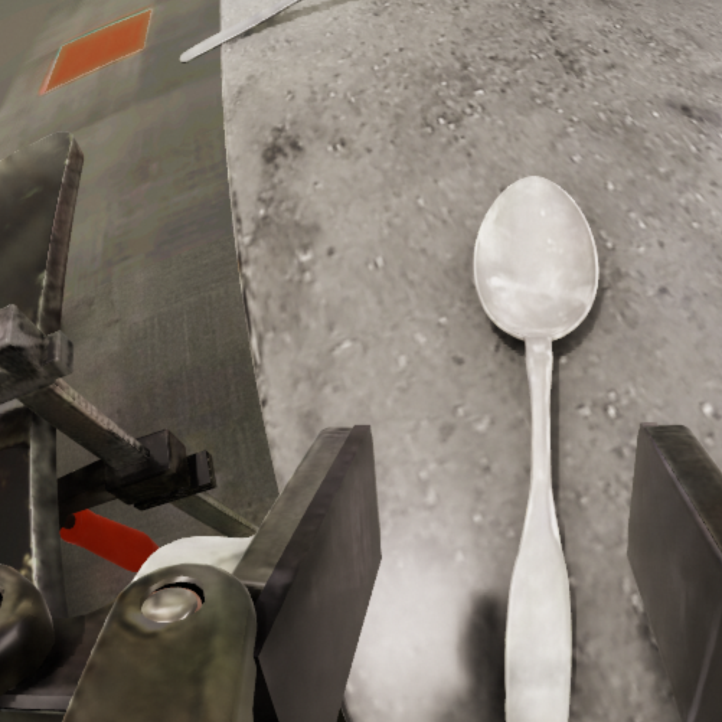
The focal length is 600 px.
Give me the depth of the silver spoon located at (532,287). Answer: About 179 millimetres from the camera.
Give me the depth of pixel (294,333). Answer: About 193 millimetres from the camera.
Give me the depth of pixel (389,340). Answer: About 183 millimetres from the camera.
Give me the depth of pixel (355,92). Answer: About 263 millimetres from the camera.
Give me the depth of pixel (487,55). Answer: About 263 millimetres from the camera.
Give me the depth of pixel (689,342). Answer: About 160 millimetres from the camera.
